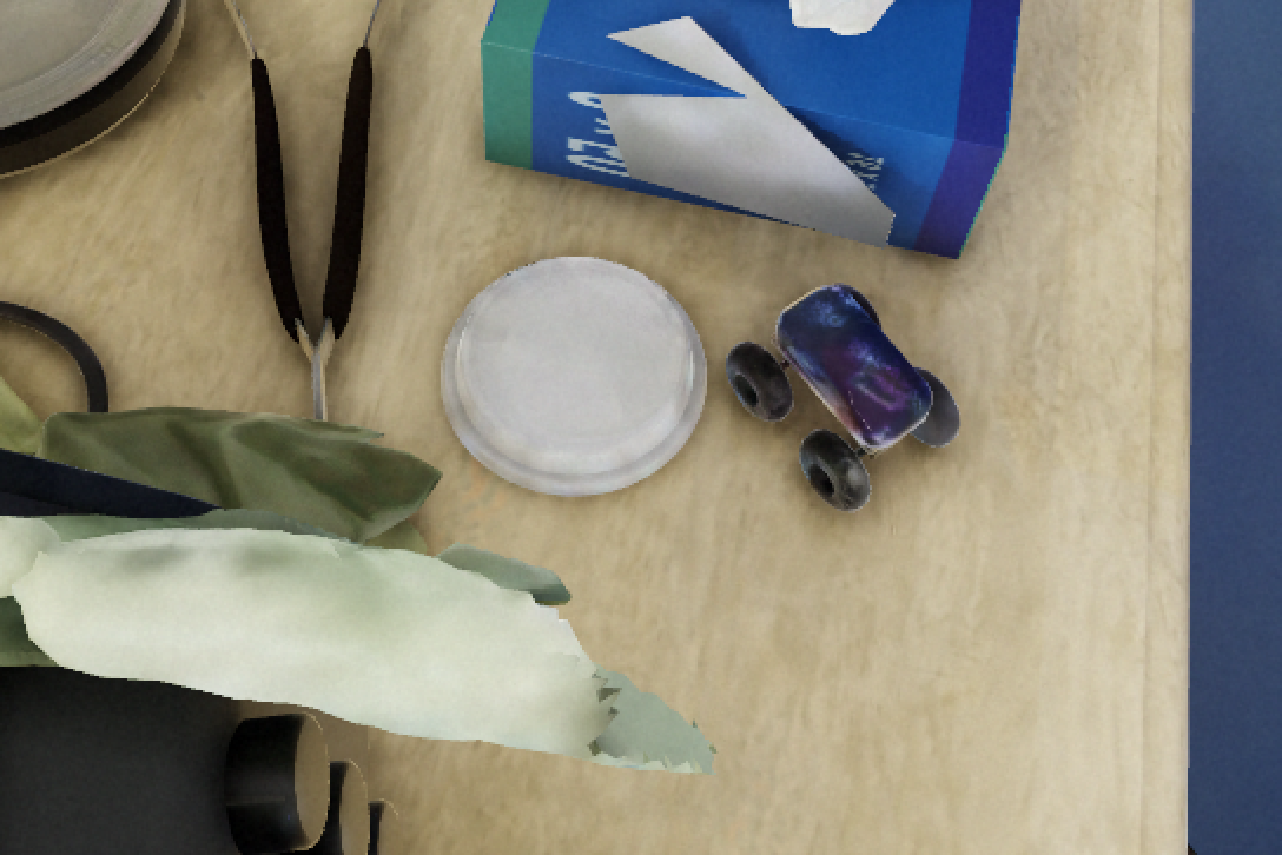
Hey, how wide's the small white lid?
[A] 33.2 centimetres
[B] 17.5 centimetres
[C] 9.2 centimetres
C
Do you think the pale green cloth at (281, 627) or the small white lid is closer to the camera?
[A] the small white lid
[B] the pale green cloth
B
